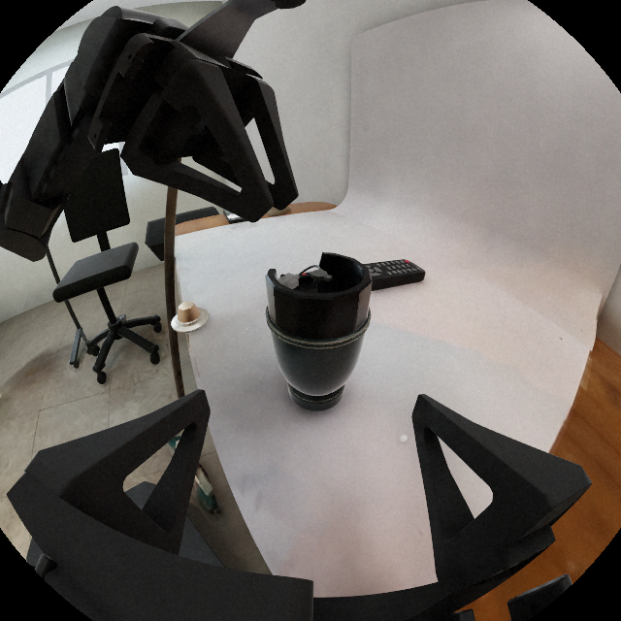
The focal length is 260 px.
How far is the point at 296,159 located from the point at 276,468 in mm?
1051

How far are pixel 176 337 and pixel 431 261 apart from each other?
0.52 metres

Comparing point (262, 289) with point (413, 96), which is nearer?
point (262, 289)

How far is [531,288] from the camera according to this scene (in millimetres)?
318

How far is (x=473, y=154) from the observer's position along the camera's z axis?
1.166ft

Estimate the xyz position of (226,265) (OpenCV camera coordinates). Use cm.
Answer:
(-13.2, -7.1, 39.3)

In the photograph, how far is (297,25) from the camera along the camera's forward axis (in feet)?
1.89

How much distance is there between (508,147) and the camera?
0.946 feet

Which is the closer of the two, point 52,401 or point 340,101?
point 340,101

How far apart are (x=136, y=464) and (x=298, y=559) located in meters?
0.11

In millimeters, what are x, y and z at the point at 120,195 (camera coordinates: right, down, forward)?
(-1034, -627, 1065)

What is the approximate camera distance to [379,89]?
46.5cm

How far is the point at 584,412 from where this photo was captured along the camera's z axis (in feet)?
0.46

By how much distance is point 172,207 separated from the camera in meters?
0.39

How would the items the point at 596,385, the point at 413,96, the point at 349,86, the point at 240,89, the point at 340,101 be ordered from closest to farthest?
the point at 240,89, the point at 596,385, the point at 413,96, the point at 349,86, the point at 340,101

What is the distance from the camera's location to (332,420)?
0.570 feet

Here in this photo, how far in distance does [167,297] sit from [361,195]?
0.56m
